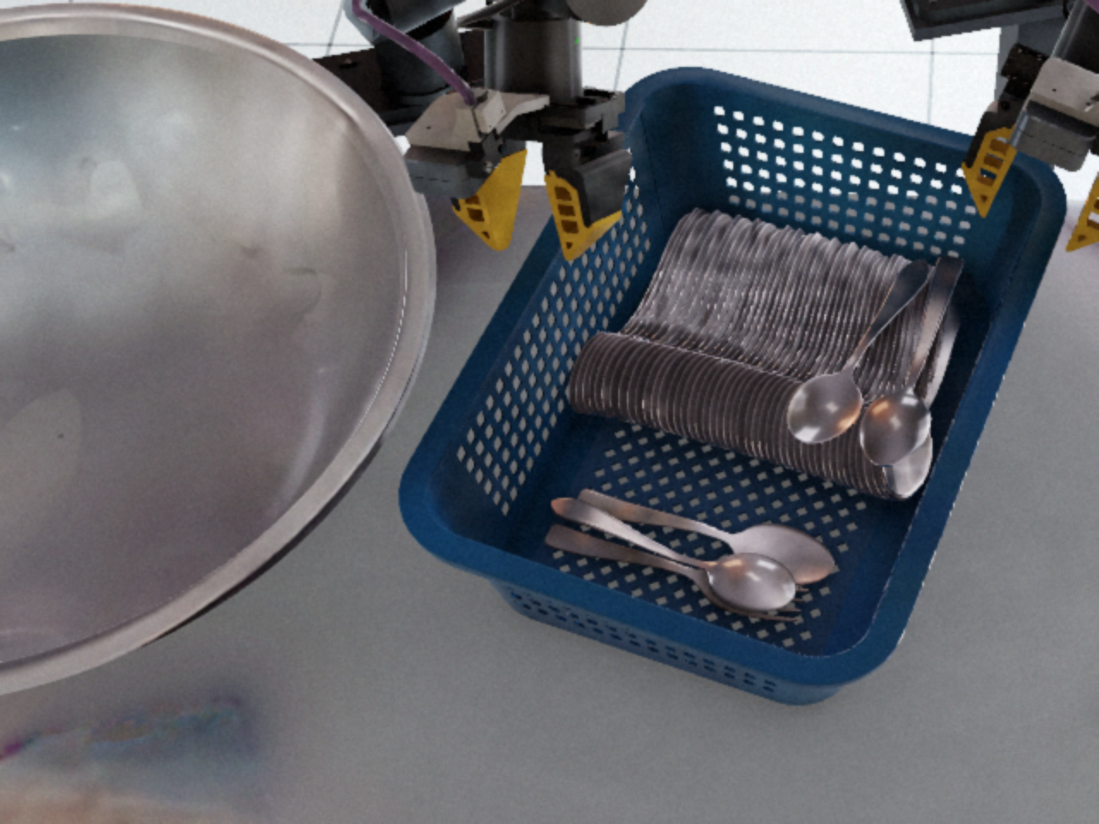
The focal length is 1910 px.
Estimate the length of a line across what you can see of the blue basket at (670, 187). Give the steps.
Actual span ≈ 29.4 cm
Edge pixels: (511, 282), (971, 461)
Span in pixels = sqrt((971 - 511)^2 + (461 - 282)^2) = 494 px
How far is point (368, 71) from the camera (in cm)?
141.5
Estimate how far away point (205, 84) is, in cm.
131.1
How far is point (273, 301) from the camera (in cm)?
130.9
